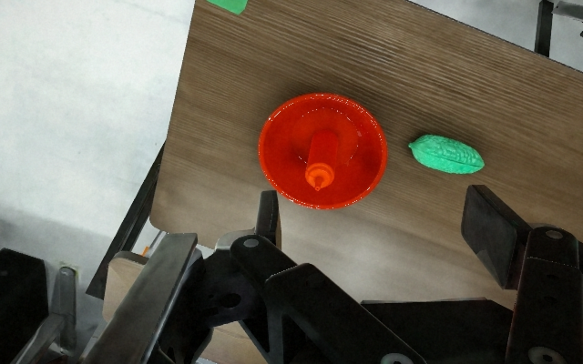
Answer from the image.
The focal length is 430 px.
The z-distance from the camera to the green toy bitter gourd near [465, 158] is 52.0 cm.
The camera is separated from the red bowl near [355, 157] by 57.2 cm.
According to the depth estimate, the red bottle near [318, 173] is 49.0 cm from the camera.
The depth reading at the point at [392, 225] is 62.7 cm.
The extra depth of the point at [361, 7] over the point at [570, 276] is 39.2 cm.
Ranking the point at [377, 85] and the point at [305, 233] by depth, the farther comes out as the point at [305, 233].
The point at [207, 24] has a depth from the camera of 52.1 cm.
